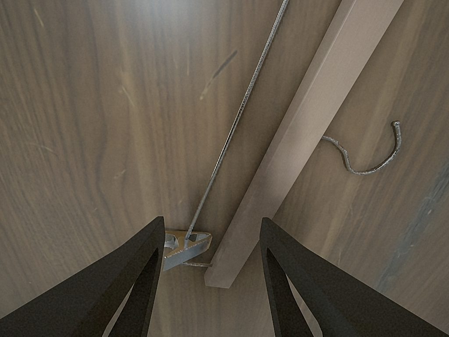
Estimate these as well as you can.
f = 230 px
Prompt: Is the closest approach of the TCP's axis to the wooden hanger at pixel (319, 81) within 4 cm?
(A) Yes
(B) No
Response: (B) No

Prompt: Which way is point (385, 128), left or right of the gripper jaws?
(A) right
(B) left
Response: (A) right

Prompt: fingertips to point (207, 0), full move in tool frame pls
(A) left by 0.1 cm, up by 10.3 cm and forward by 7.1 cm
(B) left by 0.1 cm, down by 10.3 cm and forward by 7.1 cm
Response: (A) left by 0.1 cm, up by 10.3 cm and forward by 7.1 cm

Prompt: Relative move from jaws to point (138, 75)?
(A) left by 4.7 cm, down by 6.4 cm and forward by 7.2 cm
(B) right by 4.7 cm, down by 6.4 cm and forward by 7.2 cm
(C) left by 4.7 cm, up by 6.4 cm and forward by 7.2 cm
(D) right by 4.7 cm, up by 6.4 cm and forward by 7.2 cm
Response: (C) left by 4.7 cm, up by 6.4 cm and forward by 7.2 cm

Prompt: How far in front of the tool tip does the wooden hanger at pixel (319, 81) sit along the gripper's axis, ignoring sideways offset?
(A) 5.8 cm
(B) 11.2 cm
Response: (A) 5.8 cm

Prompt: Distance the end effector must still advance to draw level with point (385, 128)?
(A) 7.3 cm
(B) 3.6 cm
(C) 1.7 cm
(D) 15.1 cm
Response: (A) 7.3 cm

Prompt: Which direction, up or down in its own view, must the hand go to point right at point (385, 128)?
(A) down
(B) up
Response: (B) up

